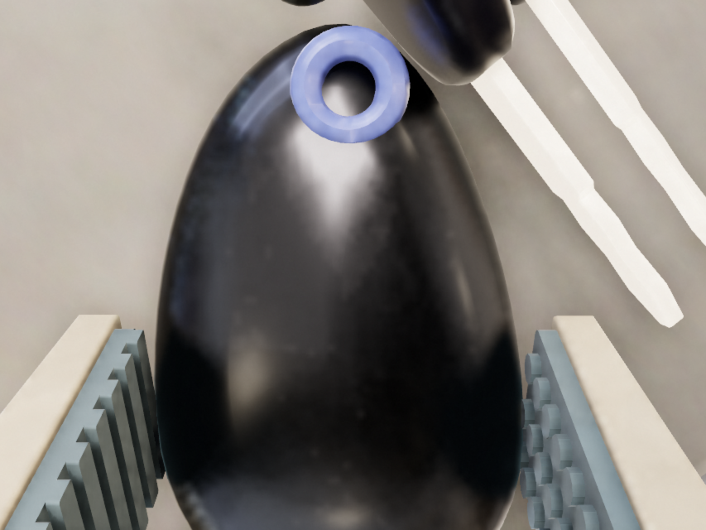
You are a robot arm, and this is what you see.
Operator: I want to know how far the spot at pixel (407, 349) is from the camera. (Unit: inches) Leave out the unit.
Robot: 2.8
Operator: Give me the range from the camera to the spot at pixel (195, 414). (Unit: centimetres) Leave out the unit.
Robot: 7.4
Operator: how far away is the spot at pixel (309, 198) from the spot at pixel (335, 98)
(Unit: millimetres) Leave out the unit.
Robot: 10
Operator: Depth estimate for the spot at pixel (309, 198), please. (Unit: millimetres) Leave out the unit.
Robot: 70
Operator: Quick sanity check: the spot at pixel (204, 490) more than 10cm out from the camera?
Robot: no
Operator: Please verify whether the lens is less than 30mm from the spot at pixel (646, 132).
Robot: no
